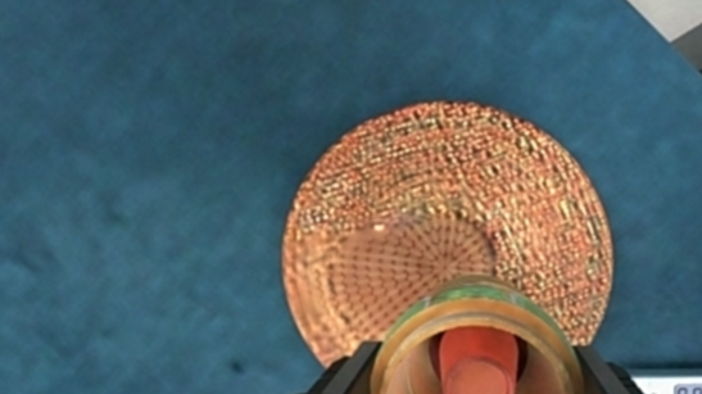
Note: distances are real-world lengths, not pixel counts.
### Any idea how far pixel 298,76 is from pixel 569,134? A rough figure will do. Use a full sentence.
The real-world distance between pixel 298,76 and pixel 569,134 is approximately 5 in.

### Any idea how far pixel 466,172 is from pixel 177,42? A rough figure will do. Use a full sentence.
The real-world distance between pixel 466,172 and pixel 177,42 is approximately 6 in.

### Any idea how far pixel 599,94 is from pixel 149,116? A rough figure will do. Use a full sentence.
The real-world distance between pixel 599,94 and pixel 149,116 is approximately 8 in.

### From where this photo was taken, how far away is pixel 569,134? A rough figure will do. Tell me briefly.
The depth at pixel 569,134 is 8 in.

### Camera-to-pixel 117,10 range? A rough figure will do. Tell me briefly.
Looking through the camera, pixel 117,10 is about 10 in away.

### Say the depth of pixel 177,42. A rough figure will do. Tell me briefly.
Pixel 177,42 appears at a camera distance of 10 in.

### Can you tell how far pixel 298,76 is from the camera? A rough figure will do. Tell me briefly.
Pixel 298,76 sits 9 in from the camera.

